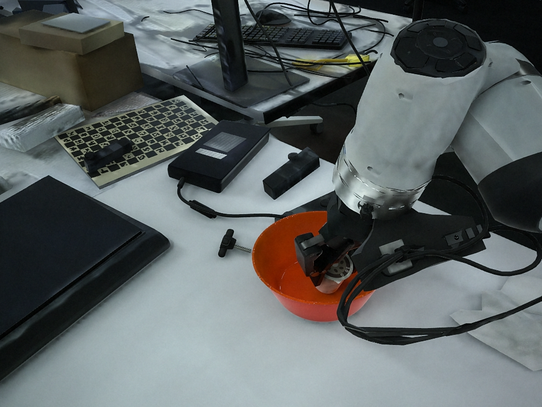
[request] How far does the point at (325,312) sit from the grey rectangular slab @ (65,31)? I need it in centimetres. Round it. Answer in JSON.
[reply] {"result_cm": 87}
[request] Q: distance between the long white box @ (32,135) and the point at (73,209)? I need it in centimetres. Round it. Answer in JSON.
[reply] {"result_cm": 30}
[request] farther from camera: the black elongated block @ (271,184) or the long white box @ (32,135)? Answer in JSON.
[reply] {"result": "long white box"}
